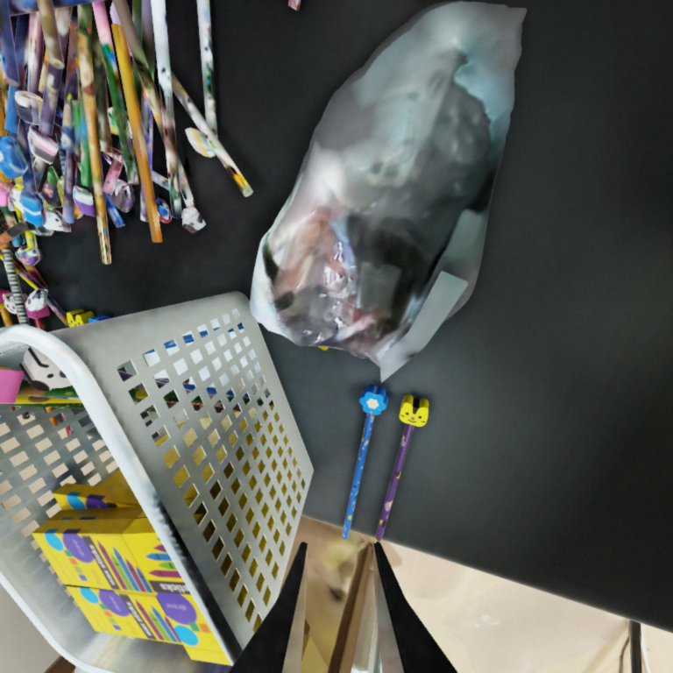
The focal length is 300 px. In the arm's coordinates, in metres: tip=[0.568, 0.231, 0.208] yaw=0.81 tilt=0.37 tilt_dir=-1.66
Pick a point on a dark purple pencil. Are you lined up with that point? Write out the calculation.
Dark purple pencil: at (415, 407)
Spot straight below the gripper: (383, 410)
Error right in the picture ≈ 0.026 m
Error up in the picture ≈ 0.006 m
Picture right, in the arm's axes = (cos(yaw), sin(yaw)) = (cos(0.81), sin(0.81)) = (0.689, 0.724)
Picture up, in the arm's axes = (-sin(yaw), cos(yaw)) = (-0.724, 0.689)
Move = error right * picture right + error up * picture up = 0.026 * (0.689, 0.724) + 0.006 * (-0.724, 0.689) = (0.014, 0.023) m
New position = tip + move = (0.568, 0.231) + (0.014, 0.023) = (0.582, 0.254) m
Length of the move = sqrt(0.014^2 + 0.023^2) = 0.027 m
Lined up (within 0.02 m)? 0.027 >= 0.02, so no
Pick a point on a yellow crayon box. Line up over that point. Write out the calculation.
Yellow crayon box: at (72, 492)
Spot straight below the gripper: (383, 410)
Error right in the picture ≈ -0.221 m
Error up in the picture ≈ -0.048 m
Picture right, in the arm's axes = (cos(yaw), sin(yaw)) = (cos(0.81), sin(0.81)) = (0.689, 0.724)
Picture up, in the arm's axes = (-sin(yaw), cos(yaw)) = (-0.724, 0.689)
Move = error right * picture right + error up * picture up = -0.221 * (0.689, 0.724) + (-0.048) * (-0.724, 0.689) = (-0.118, -0.193) m
New position = tip + move = (0.568, 0.231) + (-0.118, -0.193) = (0.450, 0.038) m
Length of the move = sqrt((-0.118)^2 + (-0.193)^2) = 0.226 m
Lined up before the move (within 0.02 m)? 0.226 >= 0.02, so no
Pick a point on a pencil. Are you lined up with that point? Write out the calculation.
Pencil: at (41, 144)
Spot straight below the gripper: (383, 410)
Error right in the picture ≈ -0.271 m
Error up in the picture ≈ 0.213 m
Picture right, in the arm's axes = (cos(yaw), sin(yaw)) = (cos(0.81), sin(0.81)) = (0.689, 0.724)
Picture up, in the arm's axes = (-sin(yaw), cos(yaw)) = (-0.724, 0.689)
Move = error right * picture right + error up * picture up = -0.271 * (0.689, 0.724) + 0.213 * (-0.724, 0.689) = (-0.341, -0.049) m
New position = tip + move = (0.568, 0.231) + (-0.341, -0.049) = (0.227, 0.182) m
Length of the move = sqrt((-0.341)^2 + (-0.049)^2) = 0.345 m
Lined up (within 0.02 m)? 0.345 >= 0.02, so no
